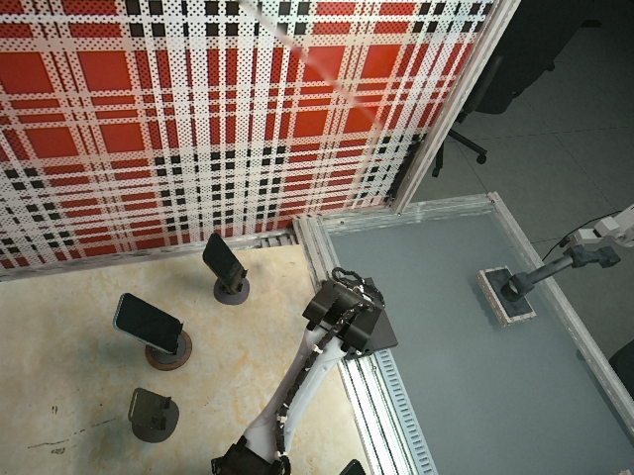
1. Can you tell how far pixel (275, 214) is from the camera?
1134 mm
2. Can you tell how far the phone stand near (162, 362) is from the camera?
884 mm
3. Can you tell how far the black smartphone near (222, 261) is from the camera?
902 mm
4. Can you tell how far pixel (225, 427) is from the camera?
848 mm
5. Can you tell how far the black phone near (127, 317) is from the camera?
771 mm
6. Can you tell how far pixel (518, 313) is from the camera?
1078 mm
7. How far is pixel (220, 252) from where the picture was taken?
897 mm
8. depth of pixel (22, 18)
581 mm
